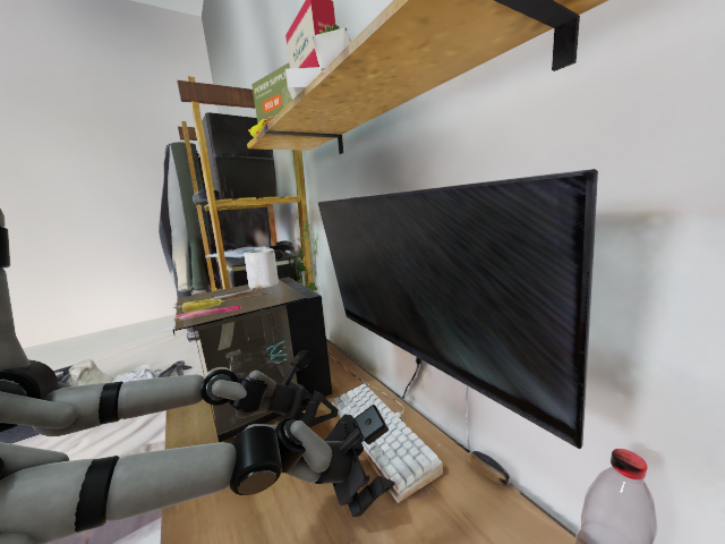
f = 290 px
the computer case at [257, 304] distance from lens = 68 centimetres
the white planter at [333, 42] distance from viewpoint = 43 centimetres
range to the white paper roll at [255, 268] = 81 centimetres
depth of the spot at [493, 321] = 34 centimetres
the brown elongated block at [503, 479] range from camera = 51 centimetres
viewer distance to the spot at [193, 506] = 52 centimetres
